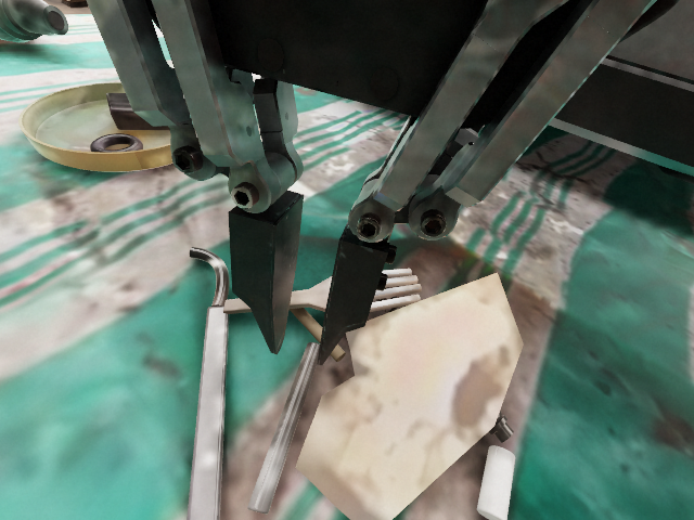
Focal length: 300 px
### distance the small white cylinder @ 498,508 and point 171,10
15.2 cm

### Give me the depth of the small white cylinder @ 498,508.
9.8 cm

### Tell me if the twig @ 315,325 is farther away than point 455,171.
Yes

### At what distance from the camera does point 655,99 appear?
19.2 cm

### Please tell me the depth of point 259,488 as seen from the camera.
9.7 cm

### Find the difference in distance from the camera, point 489,309 versus point 351,300.
5.4 cm

